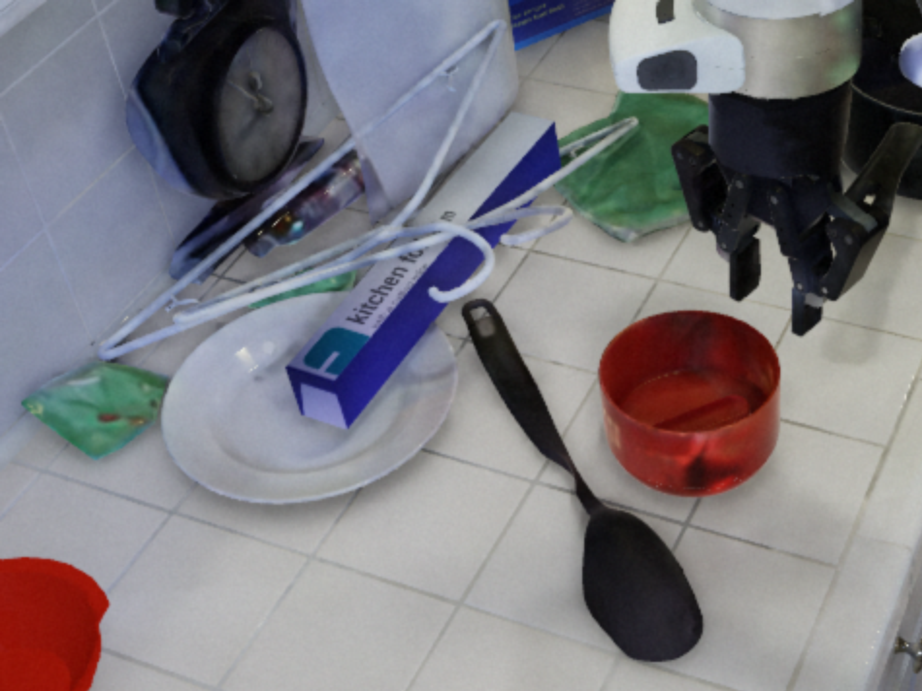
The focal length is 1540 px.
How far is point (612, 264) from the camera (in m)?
1.221
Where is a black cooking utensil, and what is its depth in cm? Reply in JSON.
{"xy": [641, 592], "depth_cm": 95.3}
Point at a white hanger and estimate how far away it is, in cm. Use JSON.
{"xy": [393, 228], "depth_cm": 115.1}
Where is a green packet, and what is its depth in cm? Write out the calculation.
Pixel: (113, 406)
Edge pixels: (58, 434), (145, 369)
Size in pixels = √((145 - 58)² + (434 - 369)²) = 109 px
Real size ≈ 8.1 cm
Distance from the camera = focal length × real size / size in pixels = 1540 × 8.1 / 109 = 114.4 cm
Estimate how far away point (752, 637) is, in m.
0.953
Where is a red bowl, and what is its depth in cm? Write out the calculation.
Pixel: (691, 418)
Edge pixels: (601, 403), (779, 403)
Size in pixels = 779 - 601 = 178 px
Real size ≈ 11.7 cm
Distance from the camera = focal length × real size / size in pixels = 1540 × 11.7 / 178 = 101.2 cm
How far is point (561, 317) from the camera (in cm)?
117.9
